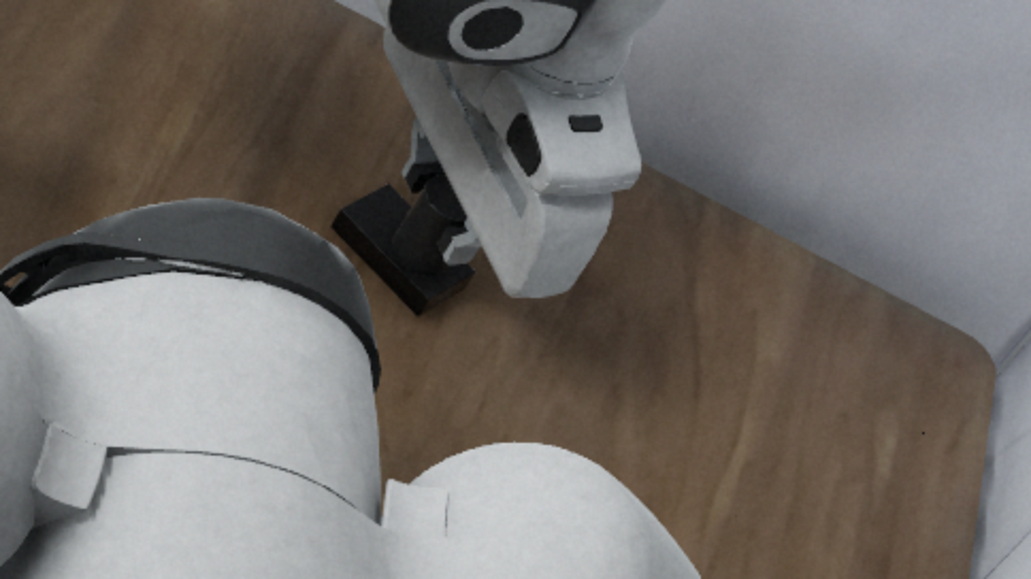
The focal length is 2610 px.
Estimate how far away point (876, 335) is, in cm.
171.5
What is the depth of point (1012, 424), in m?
1.702
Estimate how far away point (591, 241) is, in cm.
142.4
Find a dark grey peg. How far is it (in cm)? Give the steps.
Location: (414, 239)
Edges: (381, 187), (443, 302)
Size in pixels = sqrt((443 - 381)^2 + (302 - 187)^2) = 131 px
Physical size: about 8.1 cm
Distance from the camera = focal length * physical size / size in pixels = 2610 * 8.1 / 131 = 161.4 cm
